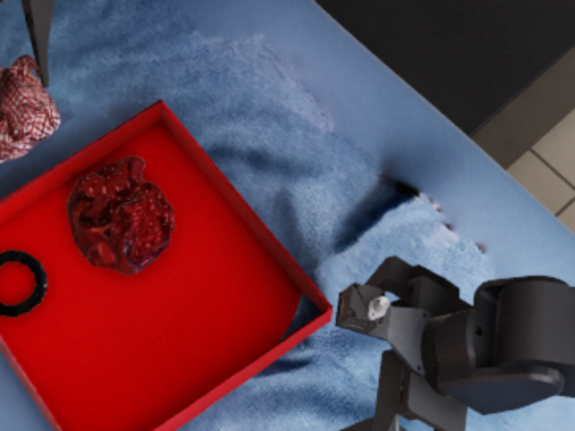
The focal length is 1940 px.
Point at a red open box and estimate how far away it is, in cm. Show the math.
Position in the image: (132, 339)
Edge pixels: (11, 366), (250, 206)
Size in the image = sqrt((250 - 11)**2 + (366 - 206)**2) = 288 px
Actual size ~ 24.5 cm
Depth = focal length * actual size / size in the image = 1940 * 24.5 / 288 = 165.0 cm
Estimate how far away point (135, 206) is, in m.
1.593
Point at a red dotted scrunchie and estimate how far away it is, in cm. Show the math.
Position in the image: (105, 206)
Edge pixels: (91, 173), (147, 264)
Size in the image = sqrt((147 - 91)**2 + (264 - 173)**2) = 107 px
Actual size ~ 9.0 cm
Depth = focal length * actual size / size in the image = 1940 * 9.0 / 107 = 163.2 cm
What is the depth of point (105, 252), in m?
1.608
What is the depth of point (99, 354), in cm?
158.6
